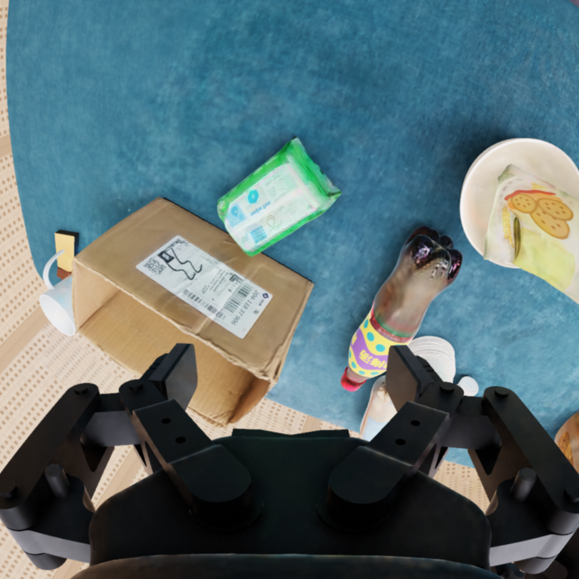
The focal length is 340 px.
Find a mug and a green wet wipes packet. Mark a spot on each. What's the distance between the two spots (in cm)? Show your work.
Mug: at (57, 305), depth ≈ 53.2 cm
Green wet wipes packet: at (273, 193), depth ≈ 33.4 cm
Difference in the image plane ≈ 44.0 cm
Depth difference = 53.2 − 33.4 = 19.8 cm
Straight-line distance = √(difference in the image plane² + depth difference²) = √(44.0² + 19.8²) = 48.2 cm
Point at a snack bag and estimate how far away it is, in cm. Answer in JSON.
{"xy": [552, 230], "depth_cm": 22.2}
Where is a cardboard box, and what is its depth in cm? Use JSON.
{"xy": [133, 265], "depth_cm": 32.7}
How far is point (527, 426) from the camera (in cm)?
7.6
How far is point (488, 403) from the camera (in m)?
0.092
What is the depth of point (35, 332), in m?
0.820
